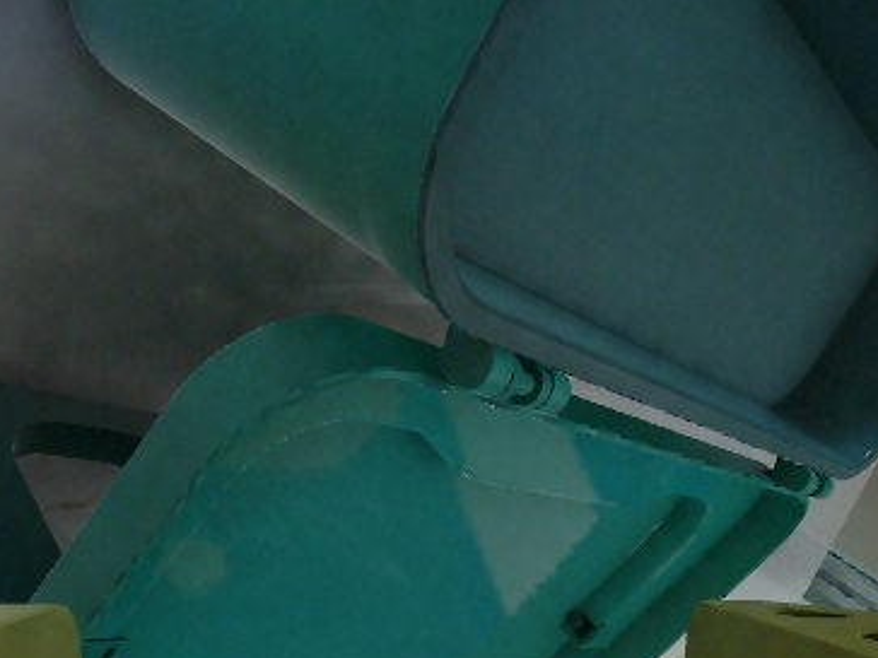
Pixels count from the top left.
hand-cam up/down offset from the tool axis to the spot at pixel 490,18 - up by 6.2 centimetres
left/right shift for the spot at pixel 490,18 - right by 1.1 centimetres
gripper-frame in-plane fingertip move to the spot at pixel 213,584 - left by 3.5 centimetres / down by 3.3 centimetres
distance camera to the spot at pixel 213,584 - 17.4 centimetres
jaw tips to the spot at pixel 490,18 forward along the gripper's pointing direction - 2.1 centimetres
